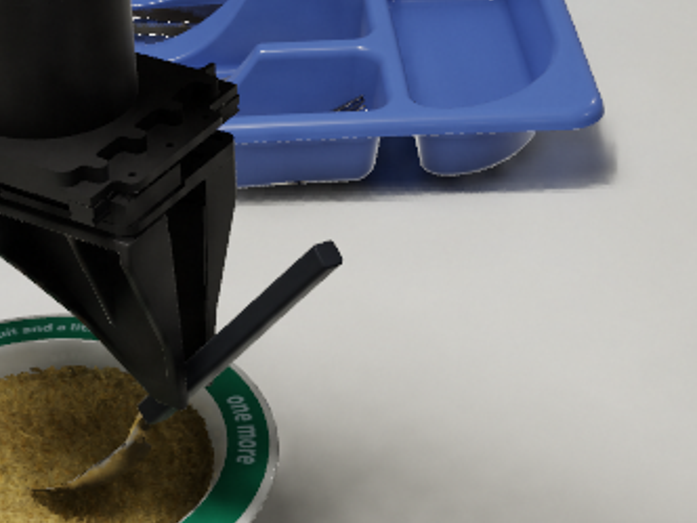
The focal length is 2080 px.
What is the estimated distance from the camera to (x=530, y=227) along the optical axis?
955 mm

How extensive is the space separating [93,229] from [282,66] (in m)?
0.38

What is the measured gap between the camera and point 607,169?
3.272 feet

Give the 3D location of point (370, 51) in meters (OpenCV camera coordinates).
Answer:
(0.011, -0.100, 0.996)

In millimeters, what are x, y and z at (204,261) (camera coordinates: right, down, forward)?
(-46, 0, 670)

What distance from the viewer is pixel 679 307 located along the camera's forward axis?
0.90 metres

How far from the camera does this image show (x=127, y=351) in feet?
2.23

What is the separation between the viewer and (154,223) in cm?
63.6

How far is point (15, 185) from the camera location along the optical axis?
0.63 meters

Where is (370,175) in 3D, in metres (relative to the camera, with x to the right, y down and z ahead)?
(0.010, -0.041, 0.991)

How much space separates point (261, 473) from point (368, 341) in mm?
154

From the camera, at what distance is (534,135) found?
1.02m

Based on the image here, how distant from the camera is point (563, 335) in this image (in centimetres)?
88.8

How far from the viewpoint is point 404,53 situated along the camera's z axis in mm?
1085
